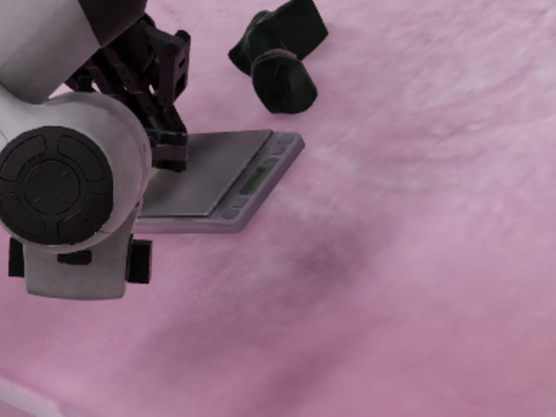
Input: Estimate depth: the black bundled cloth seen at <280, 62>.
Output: It's 5.8 feet away.
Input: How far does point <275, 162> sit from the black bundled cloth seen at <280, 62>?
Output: Straight line: 0.3 feet.
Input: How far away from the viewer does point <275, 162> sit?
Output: I'd estimate 5.6 feet.
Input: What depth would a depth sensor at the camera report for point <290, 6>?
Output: 6.0 feet, roughly.
